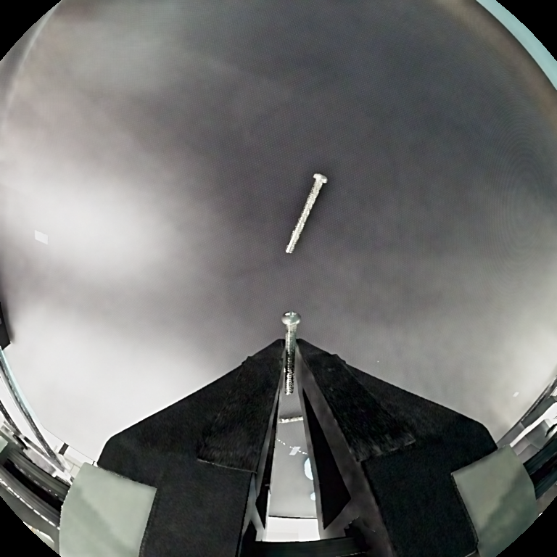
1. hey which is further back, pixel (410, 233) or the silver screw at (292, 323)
pixel (410, 233)
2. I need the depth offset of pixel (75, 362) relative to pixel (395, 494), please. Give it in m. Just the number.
0.144
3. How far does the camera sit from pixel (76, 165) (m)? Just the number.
0.106
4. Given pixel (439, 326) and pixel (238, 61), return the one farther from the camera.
pixel (439, 326)
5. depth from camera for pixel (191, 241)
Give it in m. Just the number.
0.125
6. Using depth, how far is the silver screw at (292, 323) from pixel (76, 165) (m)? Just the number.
0.162
